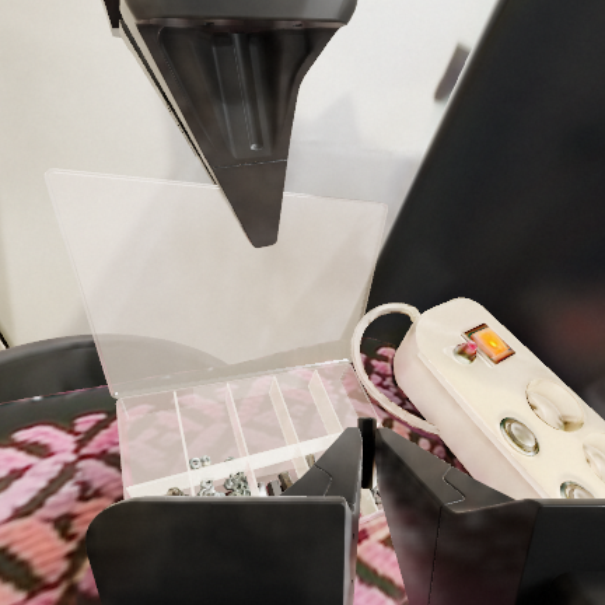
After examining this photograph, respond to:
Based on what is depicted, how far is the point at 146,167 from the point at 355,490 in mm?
486

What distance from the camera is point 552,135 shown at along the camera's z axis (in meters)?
0.25

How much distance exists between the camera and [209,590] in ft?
0.10

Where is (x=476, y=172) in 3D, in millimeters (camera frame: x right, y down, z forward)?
(150, -94, 296)

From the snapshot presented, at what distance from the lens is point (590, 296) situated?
217mm

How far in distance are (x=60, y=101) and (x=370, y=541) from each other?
480 millimetres

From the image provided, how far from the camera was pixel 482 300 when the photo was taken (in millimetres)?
288

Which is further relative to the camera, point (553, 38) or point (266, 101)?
point (553, 38)

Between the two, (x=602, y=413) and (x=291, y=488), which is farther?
(x=602, y=413)

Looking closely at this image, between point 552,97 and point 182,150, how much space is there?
0.38 meters

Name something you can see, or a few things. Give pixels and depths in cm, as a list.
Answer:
- clear small parts organizer (196, 325): 16.5 cm

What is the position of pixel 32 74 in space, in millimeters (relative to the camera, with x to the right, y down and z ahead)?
(-237, -184, 392)

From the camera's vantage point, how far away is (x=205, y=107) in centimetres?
12.2

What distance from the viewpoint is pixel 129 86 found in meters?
0.42

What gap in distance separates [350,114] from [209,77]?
453 millimetres

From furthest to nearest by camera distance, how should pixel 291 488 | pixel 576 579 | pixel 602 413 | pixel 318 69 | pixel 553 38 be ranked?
pixel 318 69
pixel 553 38
pixel 602 413
pixel 291 488
pixel 576 579

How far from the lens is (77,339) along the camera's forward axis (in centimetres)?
43.0

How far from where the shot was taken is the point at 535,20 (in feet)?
0.86
